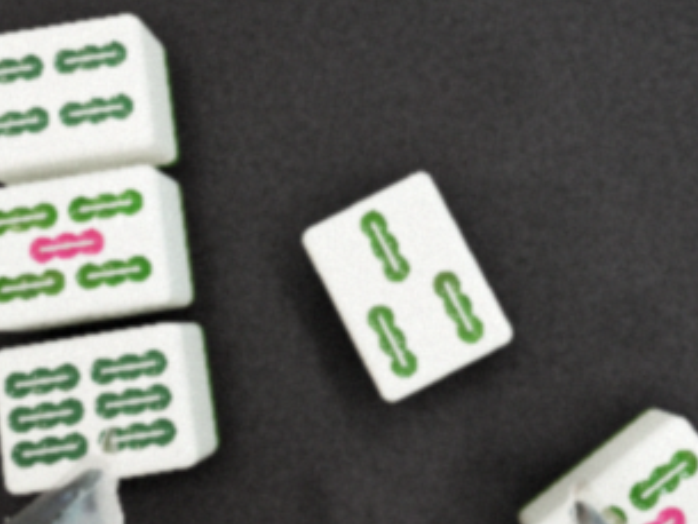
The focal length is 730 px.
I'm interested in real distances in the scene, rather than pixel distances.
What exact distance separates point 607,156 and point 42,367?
14.6 centimetres

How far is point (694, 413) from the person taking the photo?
0.576 feet

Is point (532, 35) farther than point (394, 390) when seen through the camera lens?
Yes

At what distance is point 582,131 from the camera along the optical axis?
185 millimetres

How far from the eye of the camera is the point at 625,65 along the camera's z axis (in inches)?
7.29

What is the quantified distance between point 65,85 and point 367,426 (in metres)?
0.109

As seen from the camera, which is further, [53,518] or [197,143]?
[197,143]

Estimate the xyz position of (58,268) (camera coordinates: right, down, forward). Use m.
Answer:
(-0.066, 0.002, 0.171)

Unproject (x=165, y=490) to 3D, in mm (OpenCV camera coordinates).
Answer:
(-46, 58, 187)

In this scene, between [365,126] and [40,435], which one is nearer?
[40,435]

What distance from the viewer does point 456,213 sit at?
0.186m

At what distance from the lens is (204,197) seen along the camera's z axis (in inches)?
7.58

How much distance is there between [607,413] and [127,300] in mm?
119

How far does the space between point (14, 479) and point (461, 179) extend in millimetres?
127

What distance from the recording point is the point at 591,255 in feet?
0.595

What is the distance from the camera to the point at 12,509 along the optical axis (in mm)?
190

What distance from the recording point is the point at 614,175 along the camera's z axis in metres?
0.183

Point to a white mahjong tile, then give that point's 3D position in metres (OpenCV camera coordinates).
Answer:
[113, 88], at (-0.055, -0.041, 0.174)
